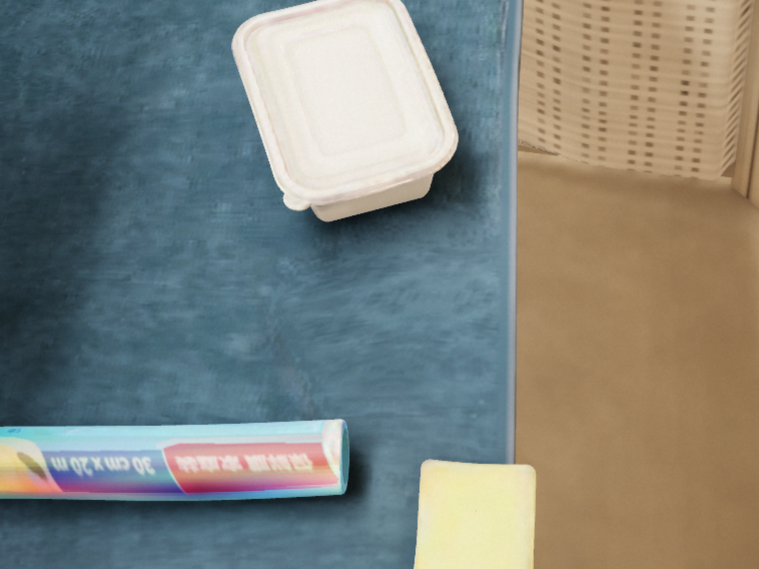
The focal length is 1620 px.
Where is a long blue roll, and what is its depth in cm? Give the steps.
Pixel: (99, 466)
Edge pixels: (173, 425), (175, 500)
Size in pixels = √((175 - 173)² + (500 - 425)²) = 75 px
Actual size ≈ 4.4 cm
Depth = focal length · actual size / size in pixels = 1620 · 4.4 / 75 = 95.0 cm
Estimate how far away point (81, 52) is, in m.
1.23
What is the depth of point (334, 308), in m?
1.07
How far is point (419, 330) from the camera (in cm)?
105.8
